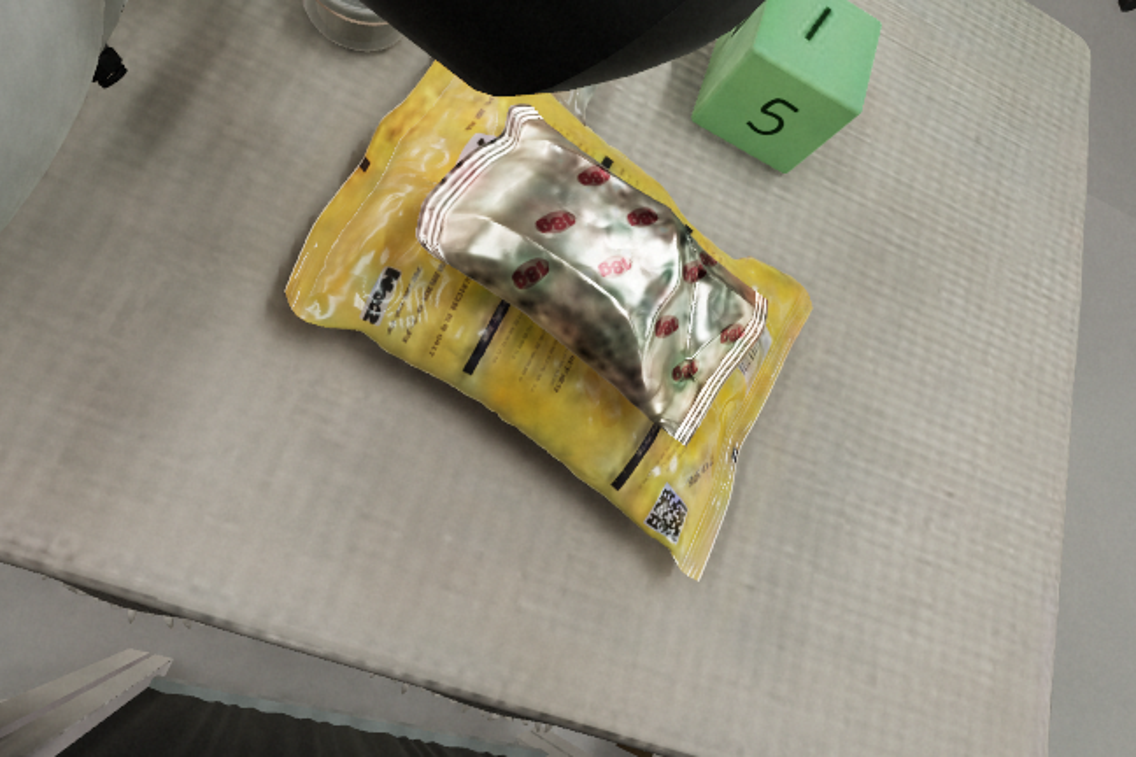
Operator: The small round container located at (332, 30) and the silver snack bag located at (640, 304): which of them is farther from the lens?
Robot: The small round container.
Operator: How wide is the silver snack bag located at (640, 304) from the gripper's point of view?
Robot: 7.7 cm.
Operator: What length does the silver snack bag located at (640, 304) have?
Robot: 15.5 cm.
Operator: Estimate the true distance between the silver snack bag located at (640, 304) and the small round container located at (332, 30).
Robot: 21.9 cm.
